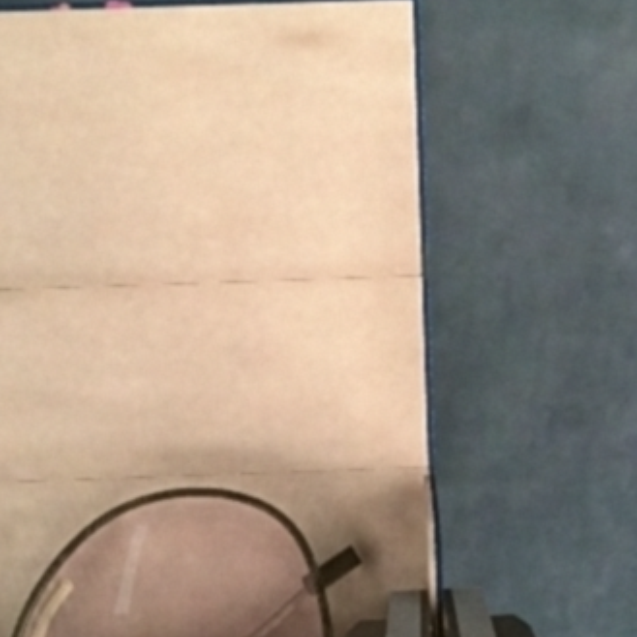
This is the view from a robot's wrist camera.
Work out which of the spot at 225,359 and the spot at 568,175 is closer to the camera. -> the spot at 225,359
At what distance from the camera does the spot at 345,82 appear? -> 171 millimeters
Identify whichever of the spot at 450,101 and the spot at 330,45 lies farther from the camera. -> the spot at 450,101
The spot at 599,558 — depth? -> 223 millimeters
The spot at 612,417 is how far from the camera? -> 220 millimeters
Quick check: how far is the spot at 345,82 from the spot at 568,175? -> 72 millimeters
What is the true 3D distance from the spot at 330,45 to the spot at 599,558? -> 141 millimeters
